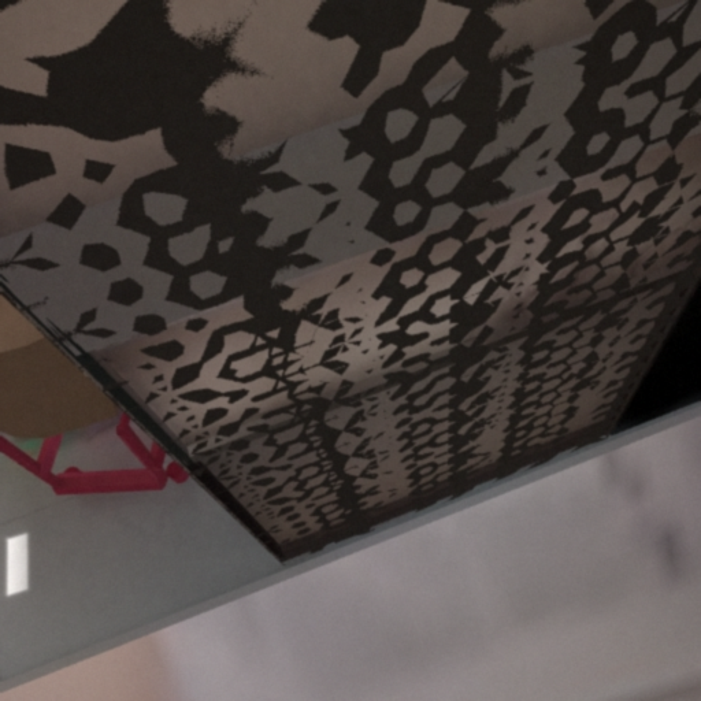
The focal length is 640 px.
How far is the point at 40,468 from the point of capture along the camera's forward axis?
1607mm

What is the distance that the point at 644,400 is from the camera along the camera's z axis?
1.536 meters

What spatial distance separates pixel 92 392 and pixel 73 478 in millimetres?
544

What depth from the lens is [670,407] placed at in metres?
1.660

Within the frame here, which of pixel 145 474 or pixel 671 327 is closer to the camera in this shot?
pixel 671 327

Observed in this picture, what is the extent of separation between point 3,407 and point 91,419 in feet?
0.587

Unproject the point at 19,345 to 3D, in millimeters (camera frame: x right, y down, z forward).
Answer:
(-586, -8, 1128)

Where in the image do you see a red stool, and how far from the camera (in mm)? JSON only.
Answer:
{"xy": [122, 481], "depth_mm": 1705}

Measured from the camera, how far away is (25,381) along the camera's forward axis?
3.976 ft

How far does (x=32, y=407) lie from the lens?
1.289 metres

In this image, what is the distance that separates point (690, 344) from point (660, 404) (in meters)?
0.327

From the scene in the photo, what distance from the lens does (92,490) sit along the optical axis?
67.86 inches

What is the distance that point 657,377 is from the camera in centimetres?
143.0

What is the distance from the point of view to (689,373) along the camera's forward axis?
148.3cm

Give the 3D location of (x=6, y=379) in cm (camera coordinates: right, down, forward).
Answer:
(-64.5, 5.5, 119.3)

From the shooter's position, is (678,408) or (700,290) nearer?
(700,290)

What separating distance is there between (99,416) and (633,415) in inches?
50.38

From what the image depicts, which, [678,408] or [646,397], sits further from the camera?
[678,408]
